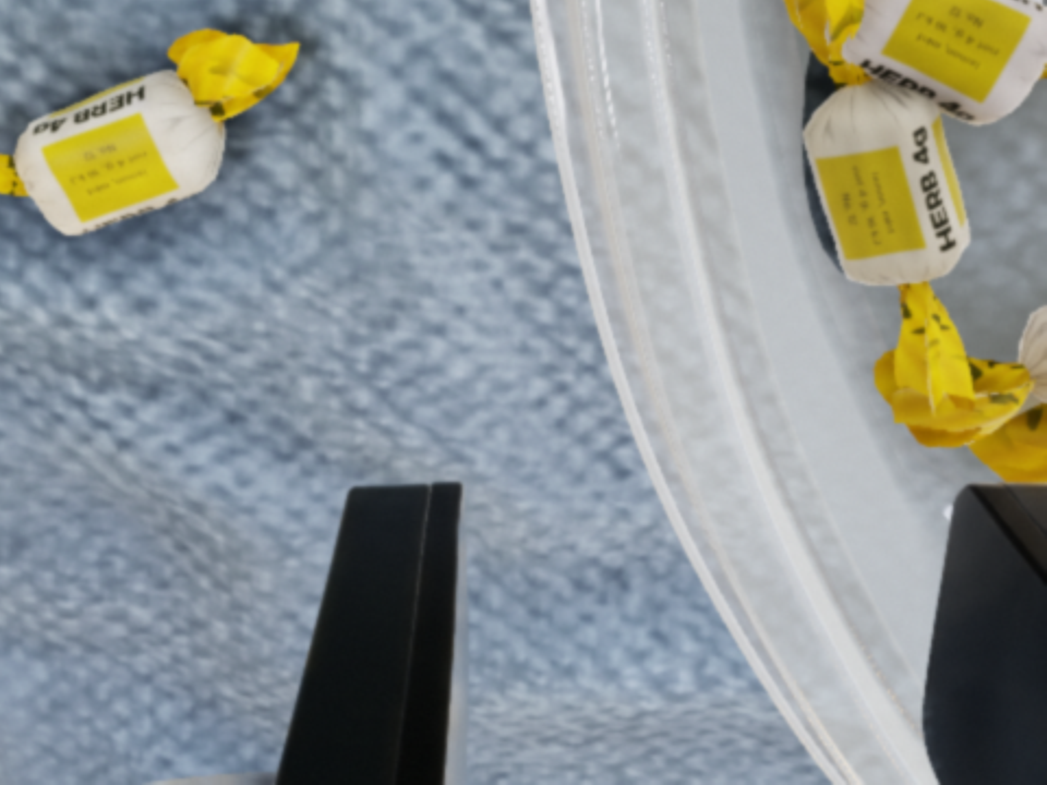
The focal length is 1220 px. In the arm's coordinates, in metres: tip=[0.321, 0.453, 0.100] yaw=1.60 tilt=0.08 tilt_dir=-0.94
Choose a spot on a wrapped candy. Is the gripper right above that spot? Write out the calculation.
Wrapped candy: at (860, 190)
Spot straight below the gripper: (663, 415)
Gap right in the image ~ 0.025 m
Gap up in the image ~ 0.008 m
Image right, in the arm's axes = (cos(yaw), sin(yaw)) = (cos(1.60), sin(1.60)) = (-0.029, 1.000)
Image up, in the arm's axes = (-sin(yaw), cos(yaw)) = (-1.000, -0.029)
Move = gap right * image right + gap up * image up = 0.025 * (-0.029, 1.000) + 0.008 * (-1.000, -0.029) = (-0.009, 0.025) m
New position = tip + move = (0.321, 0.453) + (-0.009, 0.025) = (0.312, 0.478) m
Distance to move = sqrt((-0.009)**2 + 0.025**2) = 0.027 m
Lined up (within 0.02 m)? 0.027 >= 0.02, so no
